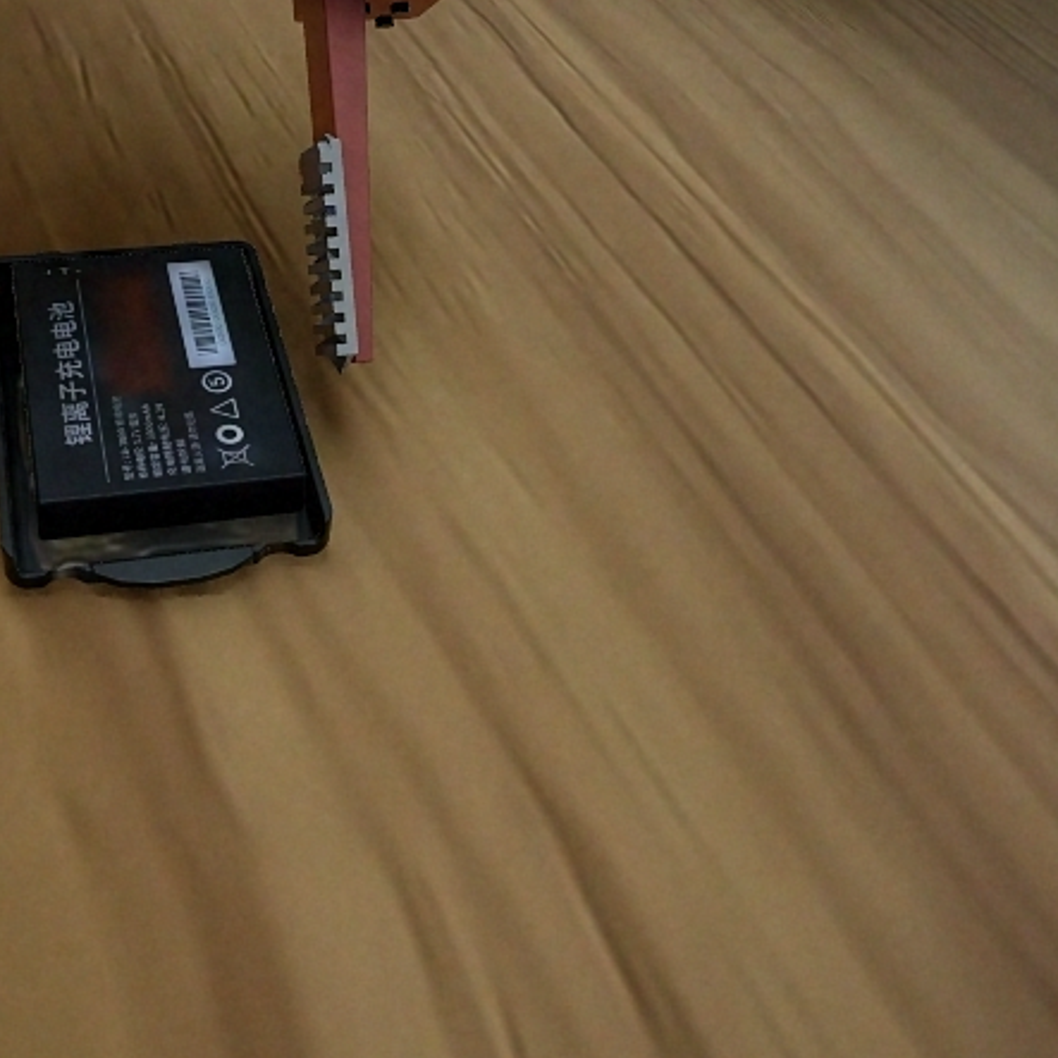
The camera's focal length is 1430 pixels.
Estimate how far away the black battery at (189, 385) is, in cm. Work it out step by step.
Physical span ≈ 4.9 cm
Endpoints: (26, 402), (279, 376)
Apparent span = √((279 - 26)² + (402 - 376)²) = 254 px
Distance from the camera = focal length × physical span / apparent span = 1430 × 4.9 / 254 = 27.6 cm
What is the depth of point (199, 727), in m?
0.236
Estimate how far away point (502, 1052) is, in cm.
20.2
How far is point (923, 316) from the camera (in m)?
0.335
